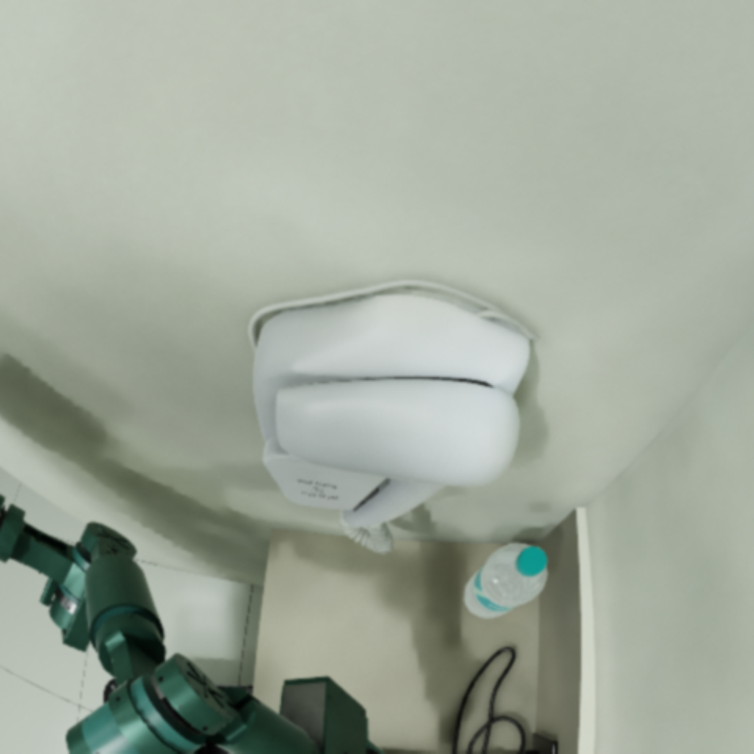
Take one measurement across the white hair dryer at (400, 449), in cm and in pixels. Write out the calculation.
Real size ≈ 13.4 cm
Opposite edges: (293, 456), (516, 443)
Apparent size = √((516 - 293)² + (456 - 443)²) = 223 px
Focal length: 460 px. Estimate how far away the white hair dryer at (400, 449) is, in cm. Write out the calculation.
Distance from the camera = focal length · real size / apparent size = 460 · 13.4 / 223 = 27.6 cm
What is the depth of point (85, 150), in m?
0.188
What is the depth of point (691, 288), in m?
0.246
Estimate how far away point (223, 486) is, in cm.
58.0
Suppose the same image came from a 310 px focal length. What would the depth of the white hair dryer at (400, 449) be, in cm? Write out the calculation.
Distance from the camera = focal length · real size / apparent size = 310 · 13.4 / 223 = 18.6 cm
